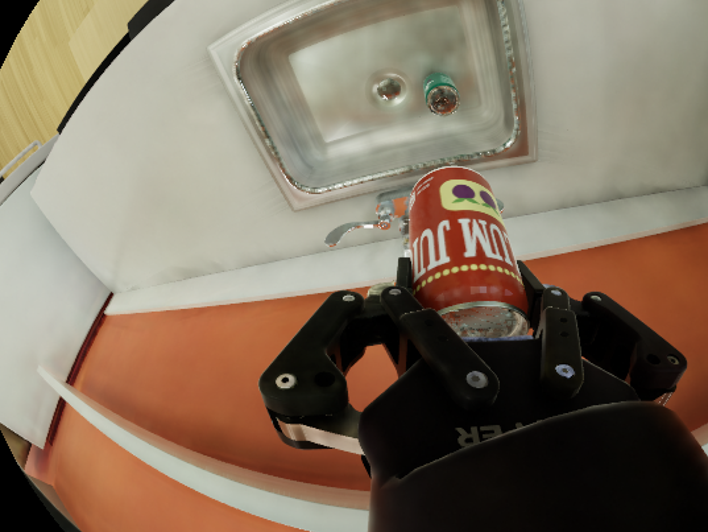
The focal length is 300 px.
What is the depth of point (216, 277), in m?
0.73
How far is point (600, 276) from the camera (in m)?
0.45
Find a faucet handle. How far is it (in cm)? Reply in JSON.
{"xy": [338, 234], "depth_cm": 51.5}
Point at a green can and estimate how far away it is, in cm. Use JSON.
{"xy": [444, 93], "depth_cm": 42.6}
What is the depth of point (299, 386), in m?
0.07
